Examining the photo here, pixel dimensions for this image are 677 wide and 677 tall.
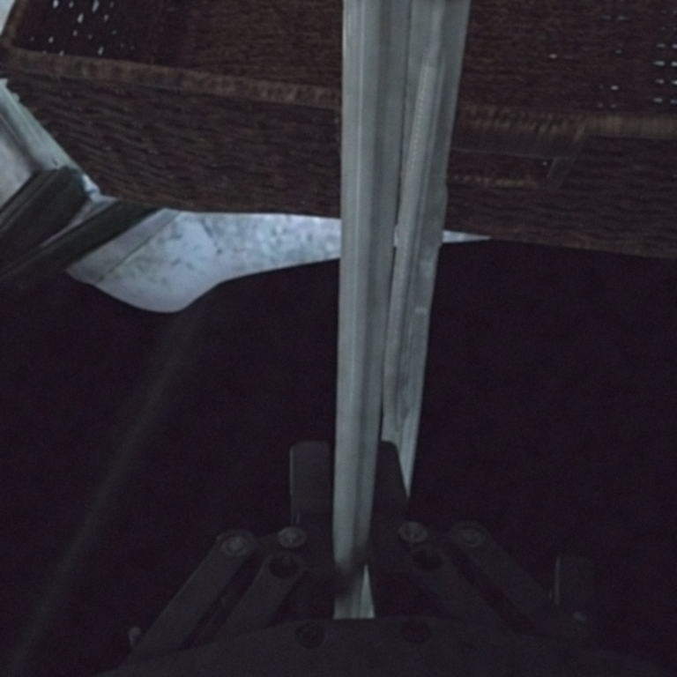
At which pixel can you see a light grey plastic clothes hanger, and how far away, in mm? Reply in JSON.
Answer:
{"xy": [437, 51], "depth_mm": 152}

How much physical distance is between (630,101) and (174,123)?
221 mm

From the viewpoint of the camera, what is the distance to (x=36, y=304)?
1.308 m

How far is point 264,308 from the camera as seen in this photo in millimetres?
1093

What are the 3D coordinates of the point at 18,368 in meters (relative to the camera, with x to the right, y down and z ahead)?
(-0.516, 0.048, 1.181)

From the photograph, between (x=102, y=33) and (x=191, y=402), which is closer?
(x=102, y=33)

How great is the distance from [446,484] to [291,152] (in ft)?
1.778

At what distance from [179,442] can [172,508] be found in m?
0.099

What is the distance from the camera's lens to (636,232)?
1.043 ft

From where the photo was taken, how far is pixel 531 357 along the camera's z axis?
0.852m

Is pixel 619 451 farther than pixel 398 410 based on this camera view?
Yes

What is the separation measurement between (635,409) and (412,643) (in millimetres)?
759

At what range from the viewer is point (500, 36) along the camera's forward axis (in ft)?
1.250

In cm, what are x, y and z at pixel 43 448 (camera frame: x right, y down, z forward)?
(-44.2, 16.4, 110.0)

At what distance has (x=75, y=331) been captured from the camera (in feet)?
4.086

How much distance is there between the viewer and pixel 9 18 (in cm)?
28.0

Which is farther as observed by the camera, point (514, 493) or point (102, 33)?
point (514, 493)

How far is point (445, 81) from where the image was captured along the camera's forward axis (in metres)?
0.164
